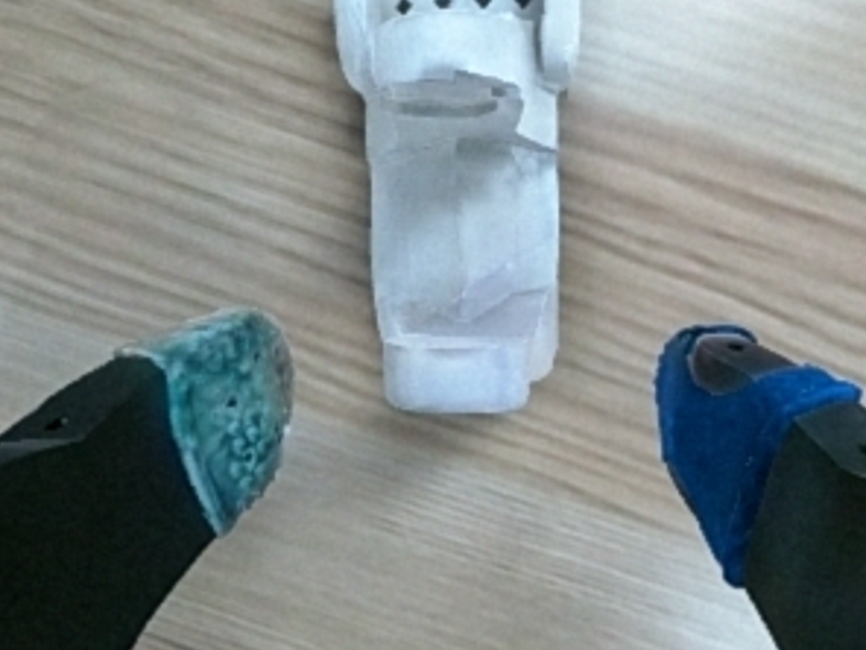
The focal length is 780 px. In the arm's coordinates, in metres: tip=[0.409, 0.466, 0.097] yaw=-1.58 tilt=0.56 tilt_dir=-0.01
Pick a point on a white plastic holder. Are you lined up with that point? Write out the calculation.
White plastic holder: at (466, 109)
Going straight down, the gripper lands at: (484, 317)
Gap right in the image ≈ -0.003 m
Gap up in the image ≈ 0.034 m
Image right, in the arm's axes = (cos(yaw), sin(yaw)) = (cos(-1.58), sin(-1.58)) = (-0.009, -1.000)
Image up, in the arm's axes = (-sin(yaw), cos(yaw)) = (1.000, -0.009)
Move = gap right * image right + gap up * image up = -0.003 * (-0.009, -1.000) + 0.034 * (1.000, -0.009) = (0.034, 0.003) m
Goal = tip + move = (0.409, 0.466) + (0.034, 0.003) = (0.443, 0.469) m
Distance to move = sqrt(0.034^2 + 0.003^2) = 0.034 m
Lined up (within 0.02 m)? 0.034 >= 0.02, so no
